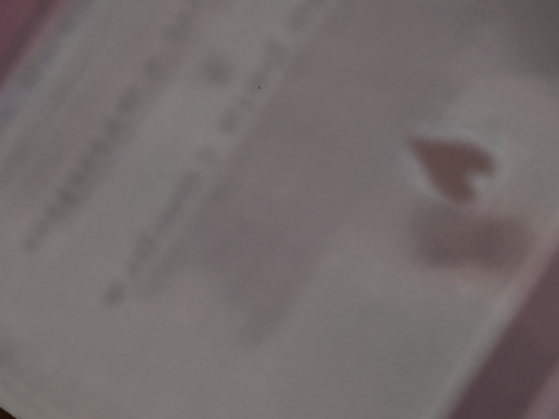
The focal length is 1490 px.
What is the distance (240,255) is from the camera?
18.6 cm

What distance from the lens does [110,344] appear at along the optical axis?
7.33 inches

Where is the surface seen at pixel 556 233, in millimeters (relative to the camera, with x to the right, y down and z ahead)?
(33, 3, 181)

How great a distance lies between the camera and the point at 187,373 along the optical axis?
0.18 metres

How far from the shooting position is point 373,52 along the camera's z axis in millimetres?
189

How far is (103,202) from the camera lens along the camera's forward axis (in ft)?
0.62

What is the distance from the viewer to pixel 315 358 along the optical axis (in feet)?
0.60

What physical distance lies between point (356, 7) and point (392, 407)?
0.05 m

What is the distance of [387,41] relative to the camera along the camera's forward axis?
18.9 centimetres

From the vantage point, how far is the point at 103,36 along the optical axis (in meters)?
0.20

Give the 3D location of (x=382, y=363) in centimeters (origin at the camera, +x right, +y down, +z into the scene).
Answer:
(1.2, 1.9, 18.1)

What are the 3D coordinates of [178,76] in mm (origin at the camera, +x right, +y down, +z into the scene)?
(-13, -17, 192)

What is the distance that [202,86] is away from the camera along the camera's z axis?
19.1 centimetres
